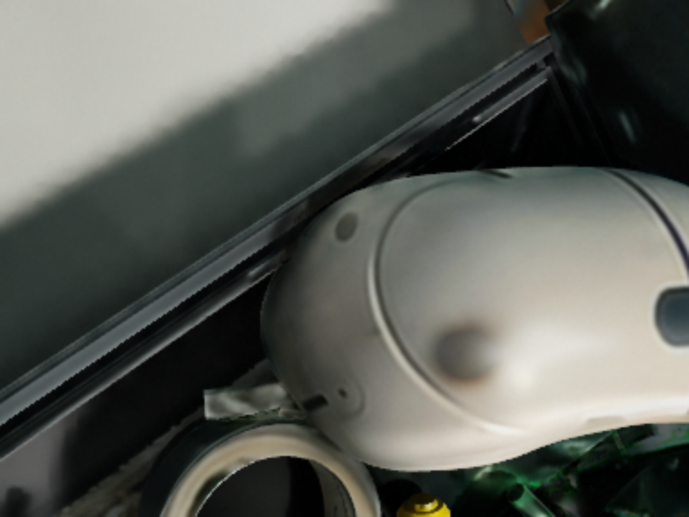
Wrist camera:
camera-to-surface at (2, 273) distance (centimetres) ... 15.8
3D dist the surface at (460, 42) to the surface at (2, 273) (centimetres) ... 13.8
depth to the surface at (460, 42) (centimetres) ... 20.8
